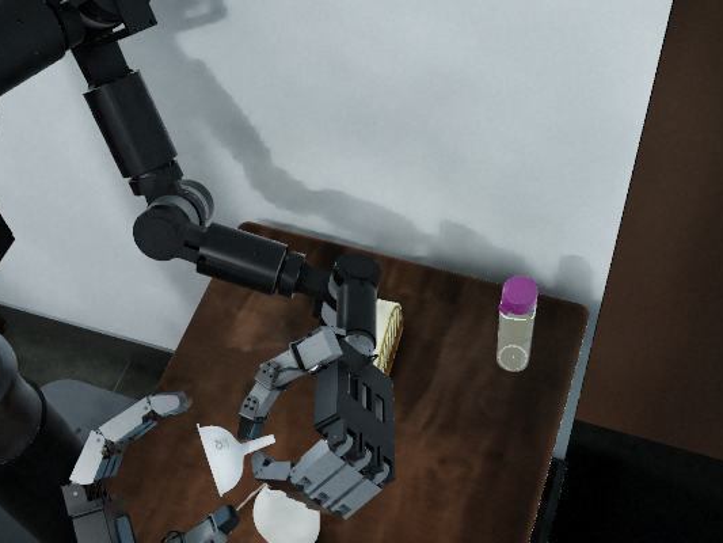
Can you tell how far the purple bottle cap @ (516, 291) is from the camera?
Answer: Roughly 1.36 m.
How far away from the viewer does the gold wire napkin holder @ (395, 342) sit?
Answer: Roughly 1.55 m.
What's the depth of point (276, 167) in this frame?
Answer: Roughly 1.62 m.
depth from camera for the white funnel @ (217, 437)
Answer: Roughly 1.10 m.
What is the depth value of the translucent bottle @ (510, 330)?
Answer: Roughly 1.42 m.
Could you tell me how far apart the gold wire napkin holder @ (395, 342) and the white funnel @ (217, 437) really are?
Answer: Roughly 0.51 m.
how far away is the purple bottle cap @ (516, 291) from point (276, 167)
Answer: Roughly 0.48 m.
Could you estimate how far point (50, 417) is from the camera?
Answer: Roughly 1.44 m.
